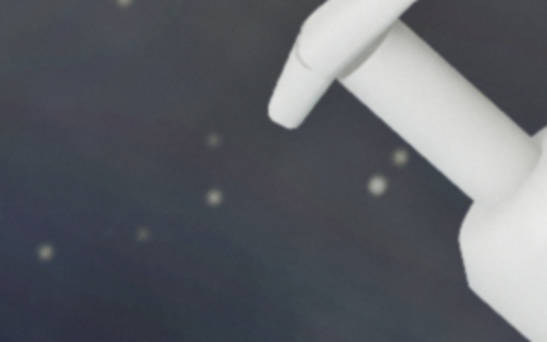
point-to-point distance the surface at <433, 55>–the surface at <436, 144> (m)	0.012
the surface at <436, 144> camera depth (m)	0.444
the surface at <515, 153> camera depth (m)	0.446
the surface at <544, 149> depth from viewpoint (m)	0.449
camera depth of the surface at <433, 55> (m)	0.444
